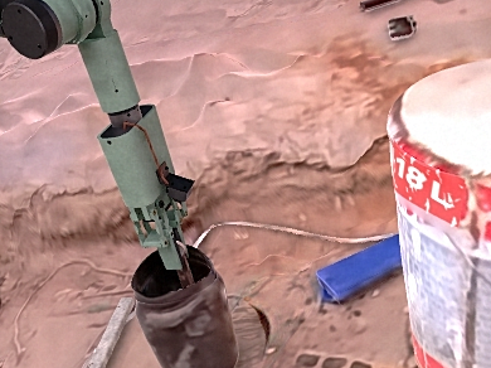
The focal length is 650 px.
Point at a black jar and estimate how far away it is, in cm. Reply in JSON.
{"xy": [202, 354], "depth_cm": 86.7}
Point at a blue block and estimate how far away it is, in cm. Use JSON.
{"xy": [351, 276], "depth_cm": 100.6}
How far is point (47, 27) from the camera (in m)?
0.624
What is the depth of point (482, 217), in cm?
60.3
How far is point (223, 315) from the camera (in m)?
0.874
